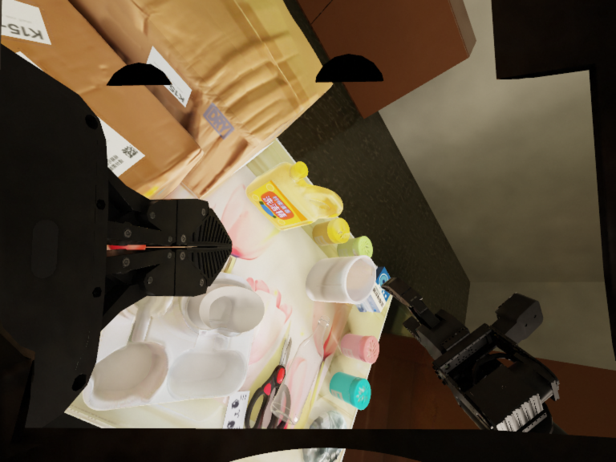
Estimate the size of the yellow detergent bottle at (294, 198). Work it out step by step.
Actual size ≈ 13.8 cm
Edge pixels: (267, 171), (316, 220)
Size in pixels = √((316 − 267)² + (220 − 171)²) = 69 px
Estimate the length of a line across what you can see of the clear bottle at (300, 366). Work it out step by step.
Actual size ≈ 5.6 cm
Edge pixels: (291, 363), (316, 373)
Size in pixels = √((316 − 291)² + (373 − 363)²) = 27 px
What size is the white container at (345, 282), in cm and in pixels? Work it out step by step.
Actual size ≈ 16.5 cm
Edge pixels: (306, 279), (376, 279)
Size in pixels = 376 − 306 = 70 px
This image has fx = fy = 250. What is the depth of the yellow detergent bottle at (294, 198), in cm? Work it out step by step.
Distance = focal length × actual size / size in pixels = 250 × 13.8 / 69 = 50.0 cm
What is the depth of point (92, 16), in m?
0.29
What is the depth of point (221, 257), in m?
0.19
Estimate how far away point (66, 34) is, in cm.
26.0
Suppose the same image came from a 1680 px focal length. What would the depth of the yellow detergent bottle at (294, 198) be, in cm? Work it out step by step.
Distance = focal length × actual size / size in pixels = 1680 × 13.8 / 69 = 336.0 cm
